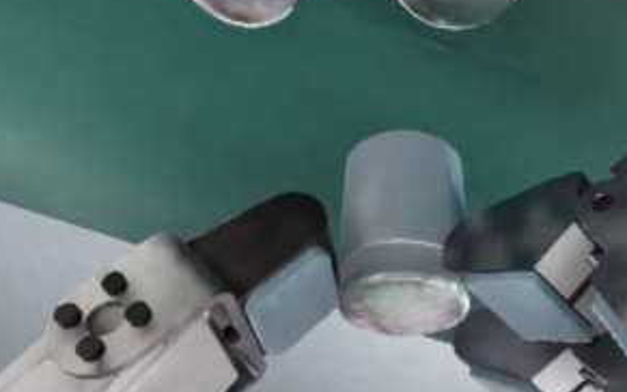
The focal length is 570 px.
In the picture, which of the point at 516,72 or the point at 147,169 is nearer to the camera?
the point at 516,72

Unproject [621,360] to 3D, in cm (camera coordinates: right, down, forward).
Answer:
(5.9, 3.2, 10.3)

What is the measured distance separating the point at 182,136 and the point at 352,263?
0.140 m

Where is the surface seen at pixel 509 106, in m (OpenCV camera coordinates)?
(0.069, -0.031, 0.192)

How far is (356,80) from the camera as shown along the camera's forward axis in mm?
199

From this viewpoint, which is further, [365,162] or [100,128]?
[100,128]

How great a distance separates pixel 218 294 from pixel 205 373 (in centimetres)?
2.0

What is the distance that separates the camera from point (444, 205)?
125mm

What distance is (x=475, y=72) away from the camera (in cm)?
18.4

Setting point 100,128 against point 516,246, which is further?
point 100,128

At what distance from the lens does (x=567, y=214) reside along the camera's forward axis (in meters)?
0.096

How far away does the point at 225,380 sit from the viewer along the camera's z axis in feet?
0.388

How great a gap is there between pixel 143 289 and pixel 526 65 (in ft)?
0.444

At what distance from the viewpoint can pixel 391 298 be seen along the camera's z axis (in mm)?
119

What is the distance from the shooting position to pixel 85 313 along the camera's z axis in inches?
3.99

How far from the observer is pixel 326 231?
0.375ft
